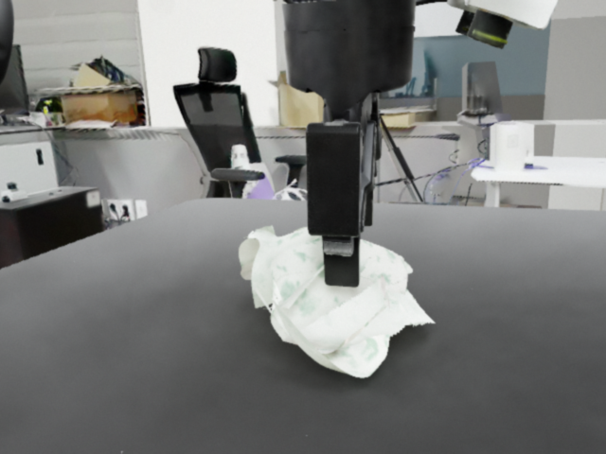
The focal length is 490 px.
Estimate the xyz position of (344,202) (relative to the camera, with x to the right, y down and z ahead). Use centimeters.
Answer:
(2.1, -1.2, 25.0)

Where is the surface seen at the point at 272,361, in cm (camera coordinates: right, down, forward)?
(-1.9, 8.5, 31.2)

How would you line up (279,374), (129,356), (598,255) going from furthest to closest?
(598,255), (129,356), (279,374)

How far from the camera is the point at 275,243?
34.0 cm

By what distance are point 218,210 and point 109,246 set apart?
0.669 feet

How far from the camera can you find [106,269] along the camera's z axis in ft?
1.65

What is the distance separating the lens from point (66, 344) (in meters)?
0.35

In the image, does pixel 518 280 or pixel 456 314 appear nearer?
pixel 456 314

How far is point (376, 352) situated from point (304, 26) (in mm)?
187

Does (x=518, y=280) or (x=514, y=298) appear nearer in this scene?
(x=514, y=298)

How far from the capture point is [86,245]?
1.940 feet

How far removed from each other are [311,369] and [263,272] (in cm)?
6.8

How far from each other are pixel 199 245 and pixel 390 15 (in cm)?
38.3

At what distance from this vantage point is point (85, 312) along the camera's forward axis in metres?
0.40

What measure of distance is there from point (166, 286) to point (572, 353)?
32.8 cm

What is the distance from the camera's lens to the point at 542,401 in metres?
0.26

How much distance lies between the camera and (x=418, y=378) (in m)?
0.29

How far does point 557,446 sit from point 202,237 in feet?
1.51

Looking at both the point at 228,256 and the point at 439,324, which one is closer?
the point at 439,324

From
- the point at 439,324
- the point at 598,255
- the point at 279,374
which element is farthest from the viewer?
the point at 598,255

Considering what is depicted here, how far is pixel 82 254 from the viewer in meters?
0.55

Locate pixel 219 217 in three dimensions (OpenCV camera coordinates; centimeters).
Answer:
(-12.0, -1.4, 71.2)

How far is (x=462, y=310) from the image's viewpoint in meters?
0.37
